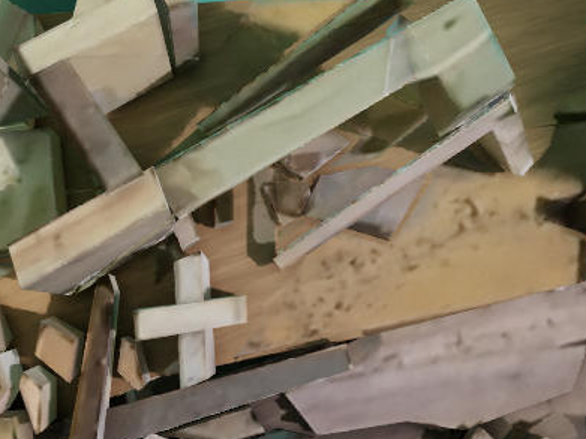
[INFO] sensor-to-small wood offcut near (137, 366) distance: 15.0in.
[INFO] 3D dist the loose board near (233, 388) to point (435, 153): 8.4in.
[INFO] nearer to lens (point (78, 35) / the loose board near (233, 388)): Point (78, 35).
[INFO] point (105, 44) distance to camera: 13.6in.
[INFO] measured depth of point (230, 405): 15.7in.
[INFO] nearer to lens (point (435, 153) / point (44, 170)): Point (435, 153).
